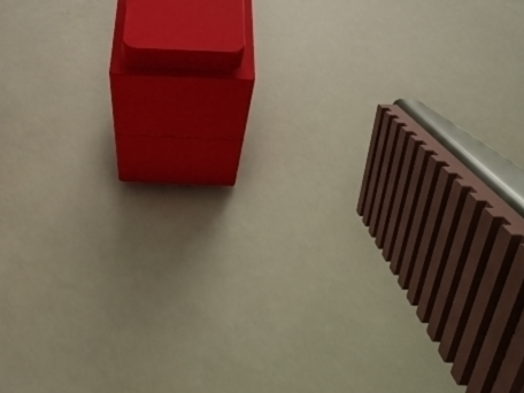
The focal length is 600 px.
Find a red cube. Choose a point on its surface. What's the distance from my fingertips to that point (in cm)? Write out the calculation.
Where the fingertips would meet: pixel (178, 139), depth ≈ 11.0 cm
Red cube: pixel (176, 25), depth ≈ 13.1 cm
Forward = object depth − fingertip depth = 13.1 − 11.0 = 2.1 cm
Right of the fingertips ≈ 0.0 cm
Down from the fingertips ≈ -2.9 cm
Straight-line distance = √(forward² + right² + down²) = √(2.1² + 0.0² + (-2.9)²) = 3.6 cm
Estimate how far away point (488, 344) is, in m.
0.062
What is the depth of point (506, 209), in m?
0.064
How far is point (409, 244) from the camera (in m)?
0.084
